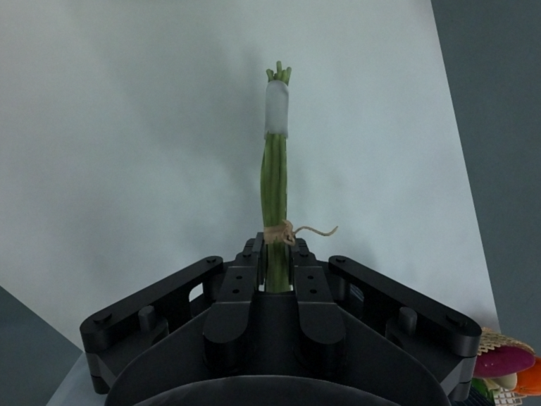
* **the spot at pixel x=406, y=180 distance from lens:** 31.7 cm.
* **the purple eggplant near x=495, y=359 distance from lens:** 35.3 cm.
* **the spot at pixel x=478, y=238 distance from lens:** 38.6 cm.
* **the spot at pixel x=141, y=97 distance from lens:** 21.3 cm.
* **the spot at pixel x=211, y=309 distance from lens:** 6.3 cm.
